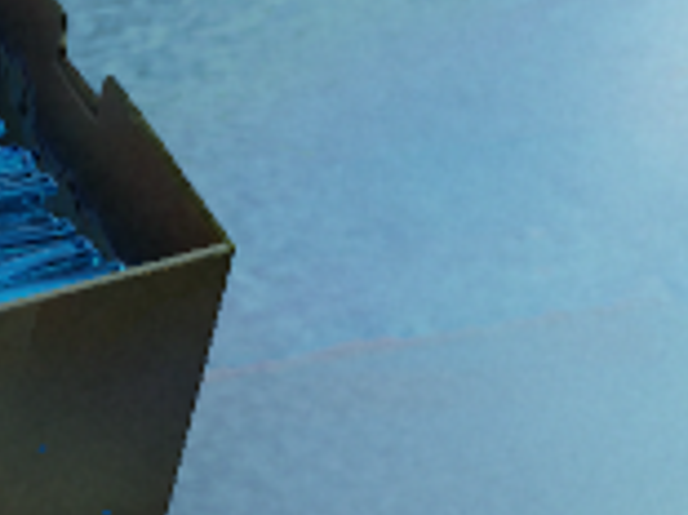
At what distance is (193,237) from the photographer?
0.727m

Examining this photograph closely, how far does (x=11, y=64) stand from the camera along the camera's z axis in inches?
35.84

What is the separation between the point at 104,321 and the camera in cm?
68.5

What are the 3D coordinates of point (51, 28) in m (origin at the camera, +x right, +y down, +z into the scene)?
(-0.140, -0.109, 0.856)

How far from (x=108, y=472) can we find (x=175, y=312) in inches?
3.20

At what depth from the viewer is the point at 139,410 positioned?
0.723 m

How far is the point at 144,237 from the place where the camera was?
77.2 cm

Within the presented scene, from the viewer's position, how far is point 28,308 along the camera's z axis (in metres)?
0.662

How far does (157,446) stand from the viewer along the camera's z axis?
741 millimetres

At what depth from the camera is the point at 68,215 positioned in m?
0.850

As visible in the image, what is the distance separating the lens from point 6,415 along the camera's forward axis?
2.258 feet

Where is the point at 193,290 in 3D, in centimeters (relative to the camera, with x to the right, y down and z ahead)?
(-5.9, 1.3, 69.9)

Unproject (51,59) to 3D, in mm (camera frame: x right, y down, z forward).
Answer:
(-140, -95, 858)
